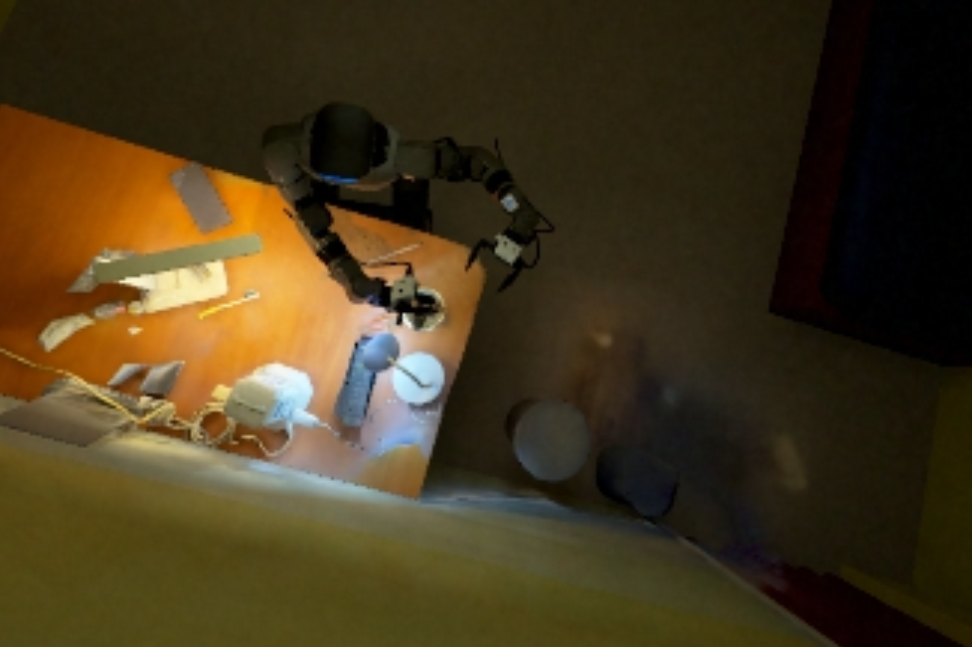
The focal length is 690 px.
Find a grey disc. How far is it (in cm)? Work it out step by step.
Position in the image: (562, 439)
Opposite edges: (547, 399), (547, 480)
Size in pixels = 480 - 399 = 81 px
Physical size ≈ 22.6 cm
Depth = focal length × physical size / size in pixels = 690 × 22.6 / 81 = 192.5 cm
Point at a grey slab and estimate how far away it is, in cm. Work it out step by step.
Position in the image: (183, 180)
Opposite edges: (182, 167), (219, 229)
Size in pixels = √((219 - 182)² + (229 - 167)²) = 72 px
Physical size ≈ 17.6 cm
Depth = focal length × physical size / size in pixels = 690 × 17.6 / 72 = 168.7 cm
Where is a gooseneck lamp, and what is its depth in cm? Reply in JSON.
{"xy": [421, 374], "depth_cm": 165.7}
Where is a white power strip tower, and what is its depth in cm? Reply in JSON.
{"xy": [263, 395], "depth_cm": 138.5}
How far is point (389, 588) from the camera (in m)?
0.98
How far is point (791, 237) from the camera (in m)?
2.66
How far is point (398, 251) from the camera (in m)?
1.72
